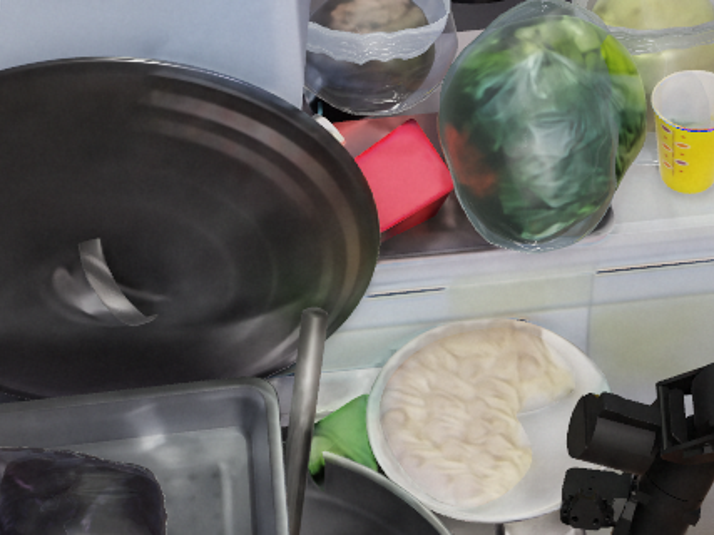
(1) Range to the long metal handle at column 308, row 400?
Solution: 5.8 ft.
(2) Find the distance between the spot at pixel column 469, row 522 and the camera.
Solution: 5.9 ft.
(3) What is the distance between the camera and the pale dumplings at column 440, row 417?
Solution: 6.0 ft.
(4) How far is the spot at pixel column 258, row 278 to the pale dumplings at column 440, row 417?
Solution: 0.8 ft.
